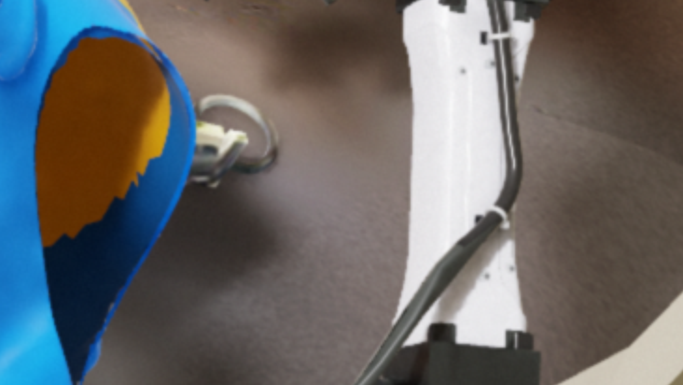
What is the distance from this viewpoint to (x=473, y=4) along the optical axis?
4.831 feet

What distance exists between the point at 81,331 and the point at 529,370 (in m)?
0.30

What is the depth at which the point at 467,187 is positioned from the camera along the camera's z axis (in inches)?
57.25

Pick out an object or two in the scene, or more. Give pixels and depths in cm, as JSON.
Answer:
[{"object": "grey ring", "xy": [262, 167], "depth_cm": 189.5}]

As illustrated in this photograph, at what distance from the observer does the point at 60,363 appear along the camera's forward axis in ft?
4.60

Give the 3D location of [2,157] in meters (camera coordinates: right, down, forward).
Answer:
(-0.181, -0.018, 1.428)

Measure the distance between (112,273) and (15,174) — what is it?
223mm

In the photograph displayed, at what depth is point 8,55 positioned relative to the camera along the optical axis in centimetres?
144.8

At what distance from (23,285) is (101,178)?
0.952ft

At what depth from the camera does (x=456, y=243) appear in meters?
1.42

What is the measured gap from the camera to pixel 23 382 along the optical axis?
139.1cm

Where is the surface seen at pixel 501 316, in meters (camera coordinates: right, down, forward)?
(0.086, 0.067, 1.449)

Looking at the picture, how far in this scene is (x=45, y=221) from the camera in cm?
169.7

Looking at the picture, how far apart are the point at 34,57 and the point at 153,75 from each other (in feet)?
0.54

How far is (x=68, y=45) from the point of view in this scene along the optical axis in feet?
4.90
